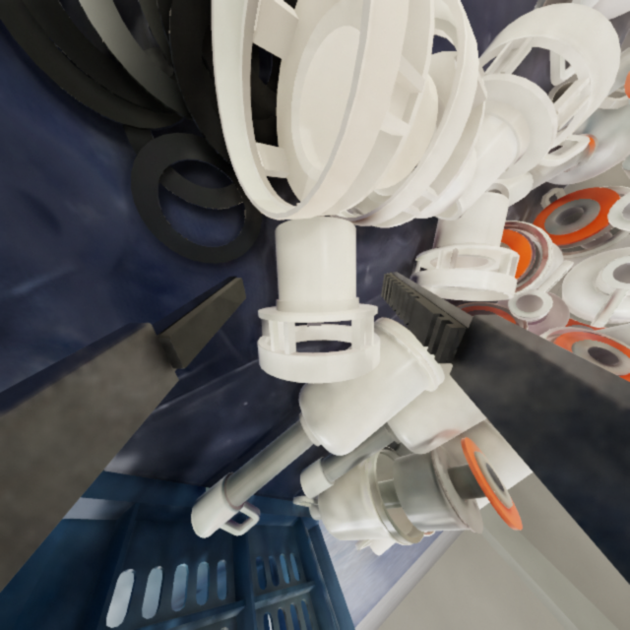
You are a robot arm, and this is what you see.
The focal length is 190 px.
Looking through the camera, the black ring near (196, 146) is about ten centimetres away.
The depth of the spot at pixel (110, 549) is thirteen centimetres.
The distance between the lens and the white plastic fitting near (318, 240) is ten centimetres.
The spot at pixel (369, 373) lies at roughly sixteen centimetres from the camera.
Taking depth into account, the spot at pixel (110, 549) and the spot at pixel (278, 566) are eighteen centimetres apart.
